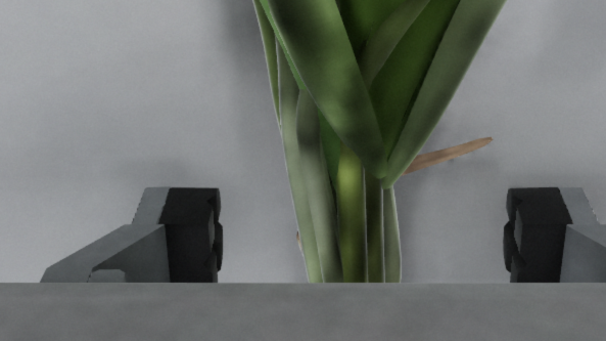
Operator: How distant is the spot at (266,329) from the spot at (171,268) (inches)? Roughly is fine.
Robot: Around 2 in.
Operator: What distance is the spot at (563,316) from the camera at (inches)? Roughly is fine.
Robot: Around 5 in.
Operator: Calculate the distance from the spot at (312,227) to the spot at (563,316). Give it in inches. Roughly is fine.
Robot: Around 3 in.
Operator: need distance the spot at (335,146) to the spot at (570,54)
Give it in inches. Roughly is fine.
Robot: Around 3 in.
Operator: the depth at the spot at (171,268) (inches)? Roughly is fine.
Robot: Around 7 in.
Operator: Say which is nearer to the lens: the spot at (570,54) or the spot at (335,146).
Robot: The spot at (335,146).
